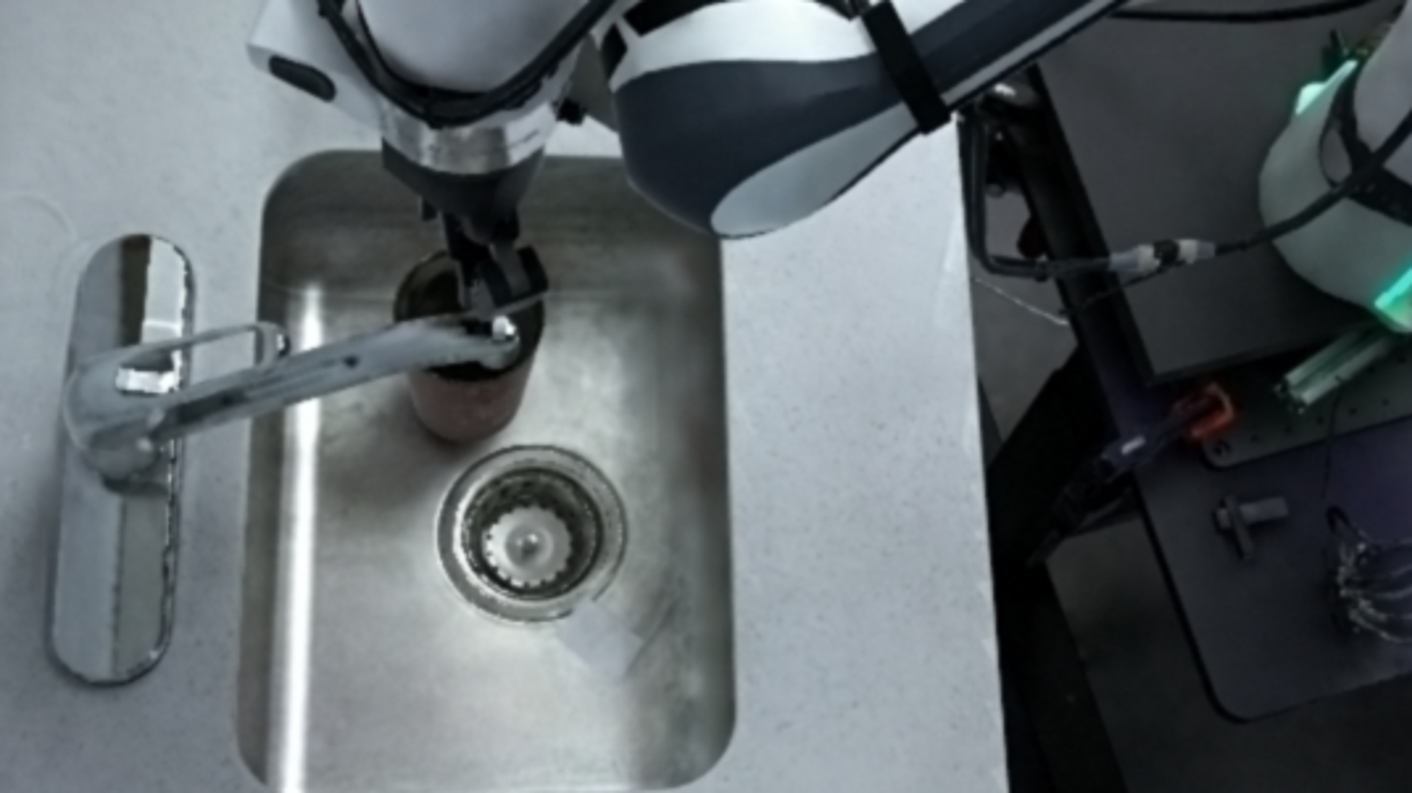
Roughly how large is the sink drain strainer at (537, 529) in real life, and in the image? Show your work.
Real span ~ 8.2 cm
Opposite edges: (484, 583), (575, 493)
Span in pixels = sqrt((575 - 484)**2 + (583 - 493)**2) = 128 px
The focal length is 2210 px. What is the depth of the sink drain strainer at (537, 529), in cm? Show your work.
Distance from the camera = focal length * real span / span in pixels = 2210 * 8.2 / 128 = 141.6 cm
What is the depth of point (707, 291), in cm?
145.9
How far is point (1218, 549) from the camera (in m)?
1.456
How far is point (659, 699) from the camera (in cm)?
136.5
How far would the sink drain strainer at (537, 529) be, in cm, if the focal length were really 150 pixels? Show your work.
Distance from the camera = focal length * real span / span in pixels = 150 * 8.2 / 128 = 9.6 cm
